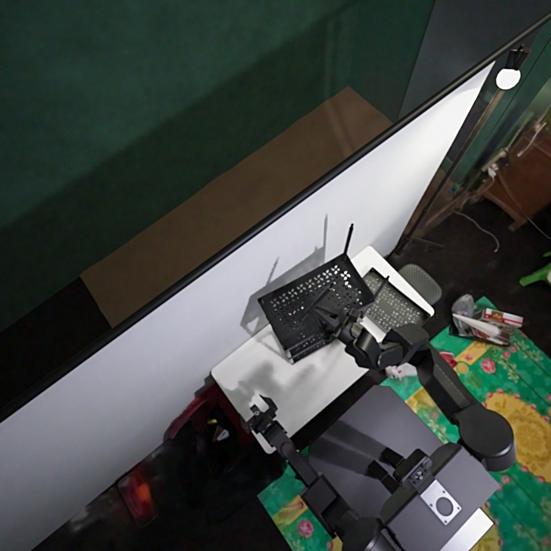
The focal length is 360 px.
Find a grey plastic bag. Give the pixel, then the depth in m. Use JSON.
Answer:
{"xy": [466, 310], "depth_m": 2.160}

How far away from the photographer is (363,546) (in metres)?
0.82

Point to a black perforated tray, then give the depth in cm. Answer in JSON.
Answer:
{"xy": [387, 306], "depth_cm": 166.4}

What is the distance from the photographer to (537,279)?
87.42 inches

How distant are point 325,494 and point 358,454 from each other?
76.9cm

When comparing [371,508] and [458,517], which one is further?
[371,508]

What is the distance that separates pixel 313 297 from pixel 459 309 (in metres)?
1.37

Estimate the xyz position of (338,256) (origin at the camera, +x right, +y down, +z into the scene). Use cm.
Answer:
(21.1, -6.4, 120.4)

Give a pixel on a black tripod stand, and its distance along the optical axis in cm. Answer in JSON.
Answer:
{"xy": [421, 216], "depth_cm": 186.6}

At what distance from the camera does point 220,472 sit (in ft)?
5.21

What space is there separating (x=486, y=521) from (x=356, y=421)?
103.2 centimetres

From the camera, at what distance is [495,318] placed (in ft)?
6.88

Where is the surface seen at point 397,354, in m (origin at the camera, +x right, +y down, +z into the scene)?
(0.364, 0.234, 1.070)

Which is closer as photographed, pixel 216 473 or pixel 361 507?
pixel 216 473

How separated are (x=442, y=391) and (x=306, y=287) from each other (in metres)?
0.51

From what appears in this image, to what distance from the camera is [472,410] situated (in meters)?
0.93

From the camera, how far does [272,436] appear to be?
1266 millimetres

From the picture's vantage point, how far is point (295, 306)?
47.24 inches

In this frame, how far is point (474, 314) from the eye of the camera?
2.17 metres

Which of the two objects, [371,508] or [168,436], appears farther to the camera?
[168,436]
